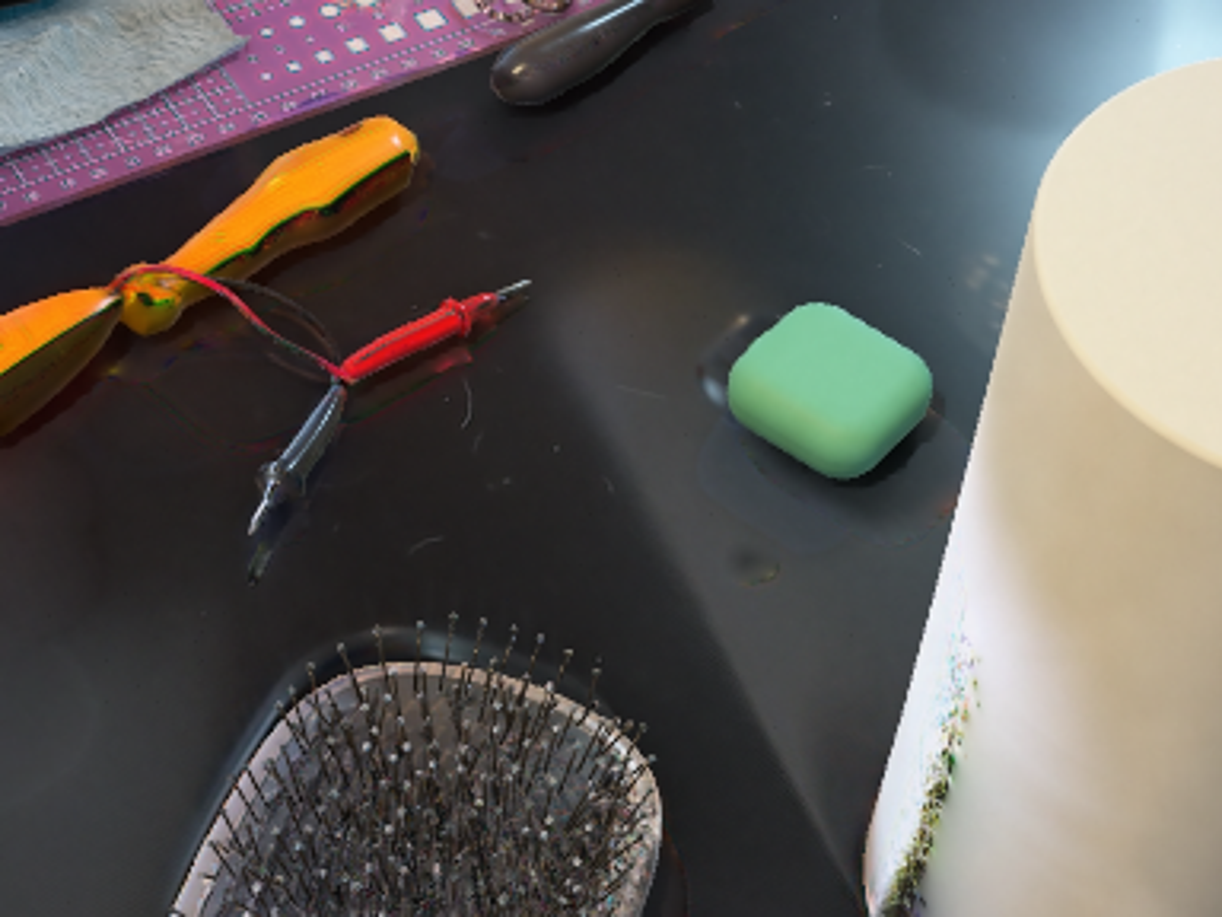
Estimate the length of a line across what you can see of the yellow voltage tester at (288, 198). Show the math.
Actual size ≈ 2.5 cm
Endpoints: (267, 167), (317, 241)
Size in the image = √((317 - 267)² + (241 - 167)²) = 89 px
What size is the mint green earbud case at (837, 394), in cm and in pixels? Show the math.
Actual size ≈ 4.8 cm
Endpoints: (754, 343), (904, 436)
Size in the image = √((904 - 754)² + (436 - 343)²) = 176 px
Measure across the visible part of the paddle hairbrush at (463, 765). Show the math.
Actual size ≈ 9.9 cm
Endpoints: (241, 765), (648, 765)
Size in the image = 648 - 241 = 407 px
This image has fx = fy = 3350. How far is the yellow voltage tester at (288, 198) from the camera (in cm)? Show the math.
Distance = focal length · actual size / size in the image = 3350 · 2.5 / 89 = 94.1 cm
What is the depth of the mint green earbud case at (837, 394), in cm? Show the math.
Distance = focal length · actual size / size in the image = 3350 · 4.8 / 176 = 91.4 cm
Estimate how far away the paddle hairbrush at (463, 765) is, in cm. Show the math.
Distance = focal length · actual size / size in the image = 3350 · 9.9 / 407 = 81.5 cm
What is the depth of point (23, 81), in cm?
96.3
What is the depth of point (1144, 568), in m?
0.650
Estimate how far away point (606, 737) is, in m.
0.820
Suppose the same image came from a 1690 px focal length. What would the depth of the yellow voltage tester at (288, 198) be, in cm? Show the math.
Distance = focal length · actual size / size in the image = 1690 · 2.5 / 89 = 47.5 cm
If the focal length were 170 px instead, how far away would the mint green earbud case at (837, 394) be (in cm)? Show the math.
Distance = focal length · actual size / size in the image = 170 · 4.8 / 176 = 4.6 cm
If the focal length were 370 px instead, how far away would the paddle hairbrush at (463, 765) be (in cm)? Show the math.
Distance = focal length · actual size / size in the image = 370 · 9.9 / 407 = 9.0 cm
